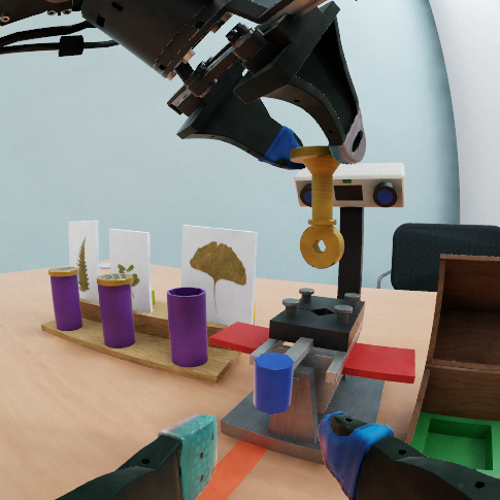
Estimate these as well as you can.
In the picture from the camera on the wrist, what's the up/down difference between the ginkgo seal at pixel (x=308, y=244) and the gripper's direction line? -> Up by 6 centimeters.
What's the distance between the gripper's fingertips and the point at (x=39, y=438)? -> 17 centimeters.
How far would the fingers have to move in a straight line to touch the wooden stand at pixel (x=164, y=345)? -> 24 centimeters.
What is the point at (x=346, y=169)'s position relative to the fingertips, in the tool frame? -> Right by 8 centimeters, up by 12 centimeters, forward by 18 centimeters.
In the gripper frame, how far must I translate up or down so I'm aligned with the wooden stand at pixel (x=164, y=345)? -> Down by 6 centimeters.
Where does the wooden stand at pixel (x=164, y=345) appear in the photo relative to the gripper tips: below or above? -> Above.
